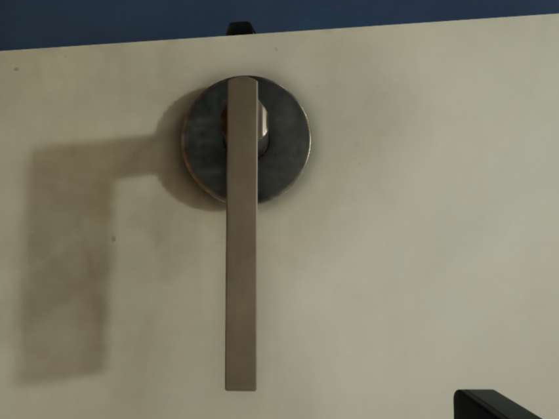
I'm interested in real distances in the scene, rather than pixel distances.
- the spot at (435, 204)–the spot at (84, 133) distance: 19cm
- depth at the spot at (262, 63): 22cm
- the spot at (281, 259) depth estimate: 22cm
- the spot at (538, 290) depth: 22cm
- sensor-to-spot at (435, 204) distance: 22cm
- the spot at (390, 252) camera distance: 22cm
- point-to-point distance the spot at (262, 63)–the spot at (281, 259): 11cm
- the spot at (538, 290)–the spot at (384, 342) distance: 9cm
